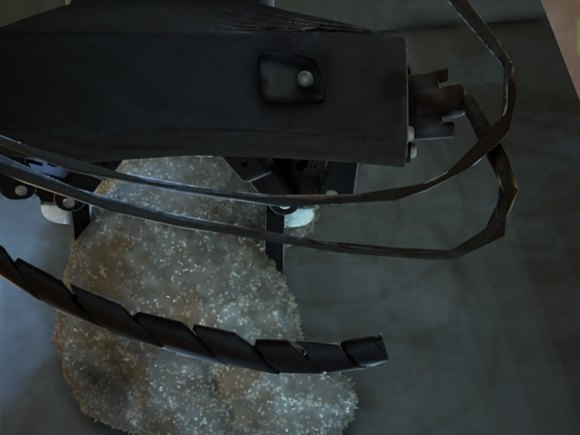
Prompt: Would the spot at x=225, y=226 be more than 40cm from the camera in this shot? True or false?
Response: true

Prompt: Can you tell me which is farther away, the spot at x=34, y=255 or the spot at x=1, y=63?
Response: the spot at x=34, y=255

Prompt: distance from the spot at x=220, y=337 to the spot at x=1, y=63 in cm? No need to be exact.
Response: 11cm

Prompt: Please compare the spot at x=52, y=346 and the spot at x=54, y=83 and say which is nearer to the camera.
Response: the spot at x=54, y=83

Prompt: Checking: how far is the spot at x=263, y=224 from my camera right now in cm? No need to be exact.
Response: 94cm

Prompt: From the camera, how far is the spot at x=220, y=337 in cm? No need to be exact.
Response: 76cm

